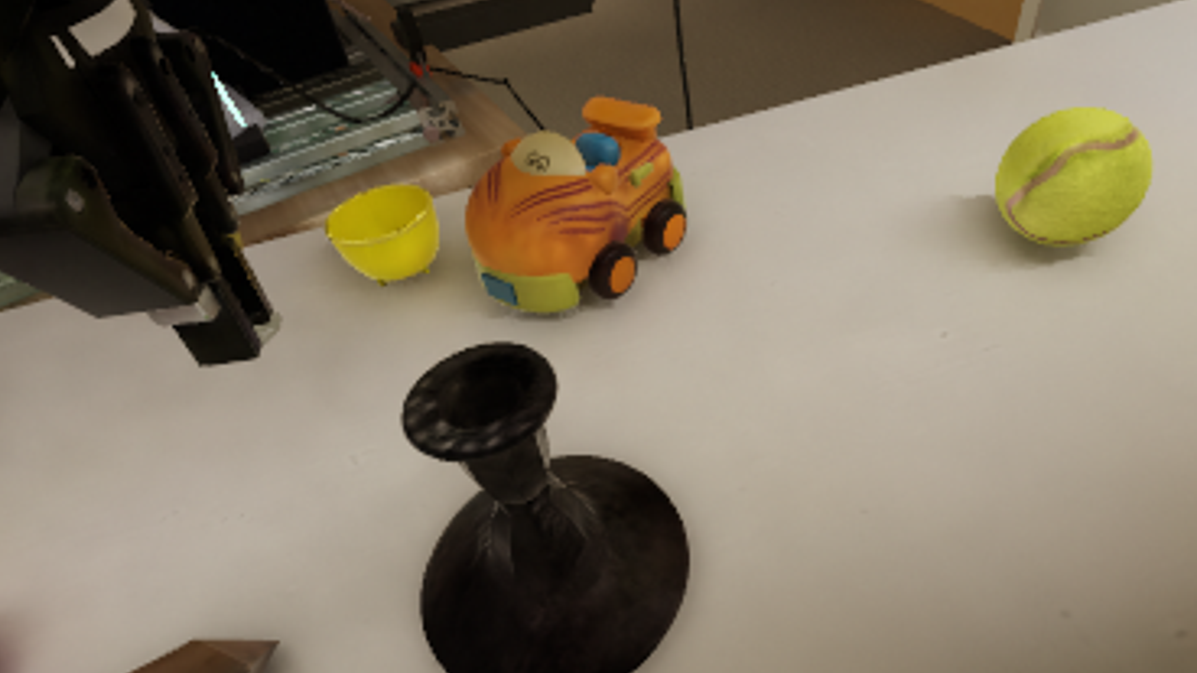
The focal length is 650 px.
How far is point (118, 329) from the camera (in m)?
0.367
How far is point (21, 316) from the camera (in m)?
0.388
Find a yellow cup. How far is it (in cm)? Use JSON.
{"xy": [391, 245], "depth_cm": 34.1}
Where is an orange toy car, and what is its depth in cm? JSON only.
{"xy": [522, 212], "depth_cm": 30.4}
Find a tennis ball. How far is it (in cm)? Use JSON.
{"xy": [1052, 177], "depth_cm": 28.9}
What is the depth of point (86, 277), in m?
0.177
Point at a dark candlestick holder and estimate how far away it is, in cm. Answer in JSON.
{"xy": [541, 622], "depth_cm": 20.5}
